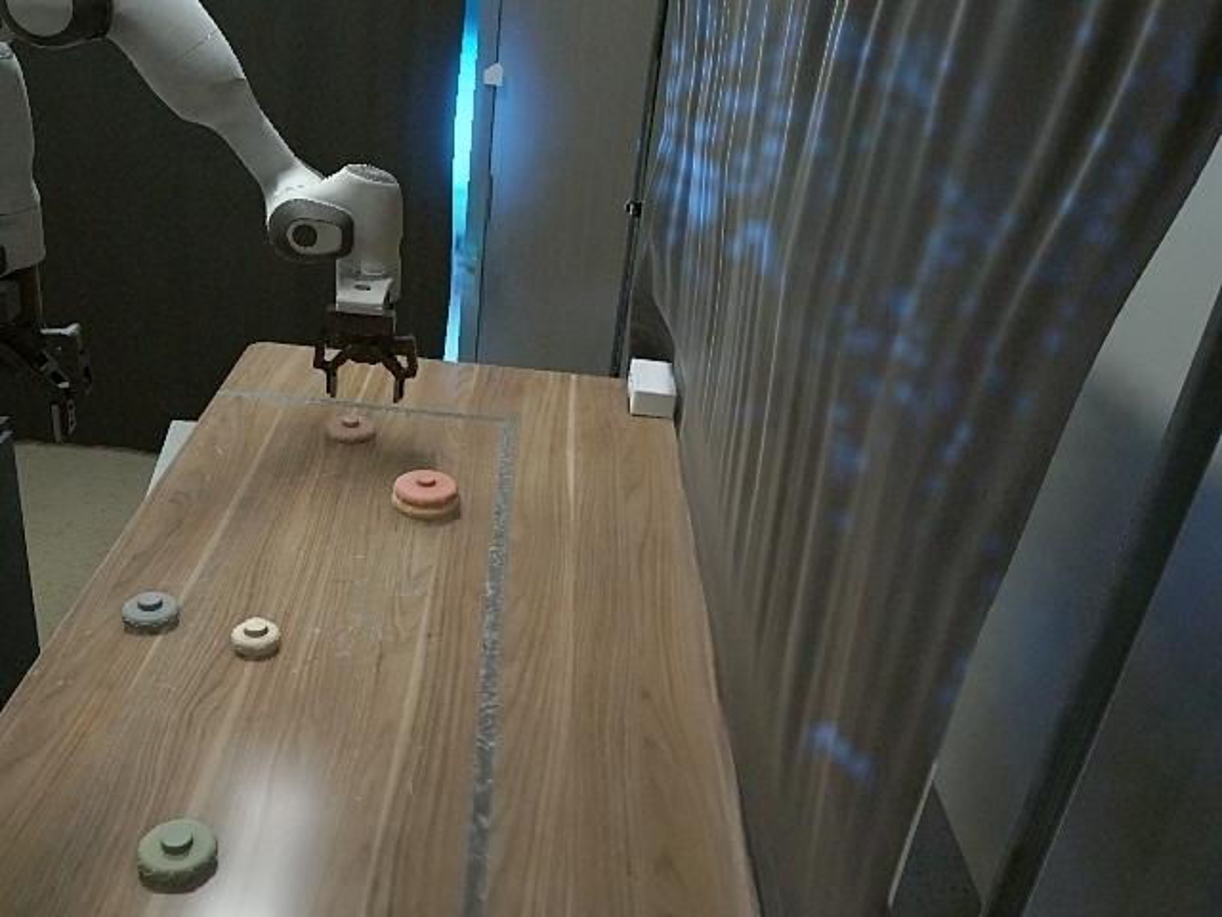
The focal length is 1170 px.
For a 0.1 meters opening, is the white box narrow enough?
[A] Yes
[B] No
A

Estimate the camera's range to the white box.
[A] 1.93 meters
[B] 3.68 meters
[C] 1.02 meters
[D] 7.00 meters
A

